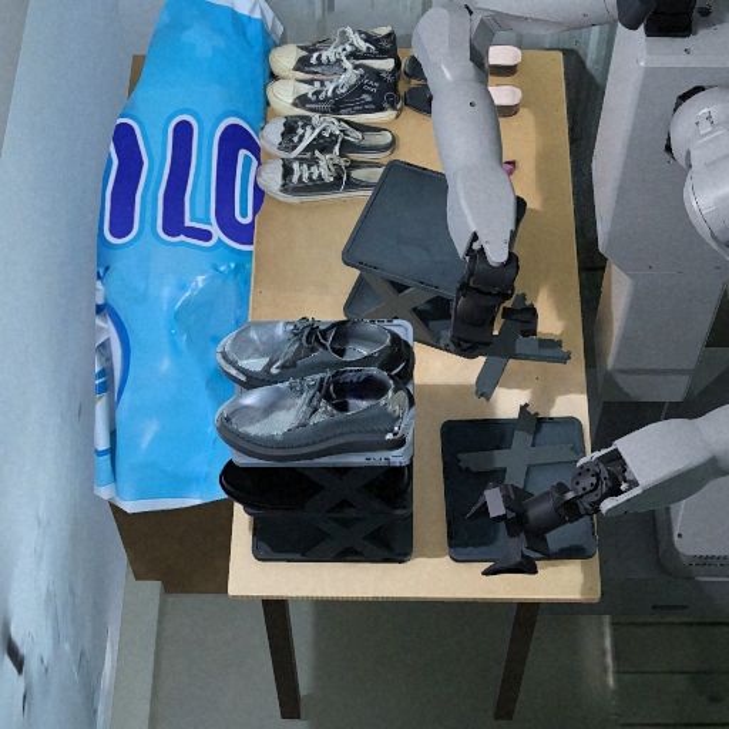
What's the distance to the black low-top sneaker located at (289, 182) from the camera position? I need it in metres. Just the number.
2.77
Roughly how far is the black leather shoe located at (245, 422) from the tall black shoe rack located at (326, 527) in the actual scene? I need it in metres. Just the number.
0.29
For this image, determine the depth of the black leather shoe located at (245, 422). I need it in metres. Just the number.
2.09
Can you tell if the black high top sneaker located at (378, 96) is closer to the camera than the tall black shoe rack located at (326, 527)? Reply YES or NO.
NO
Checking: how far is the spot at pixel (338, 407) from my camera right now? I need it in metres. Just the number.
2.11
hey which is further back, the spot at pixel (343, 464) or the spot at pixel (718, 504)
spot at pixel (718, 504)
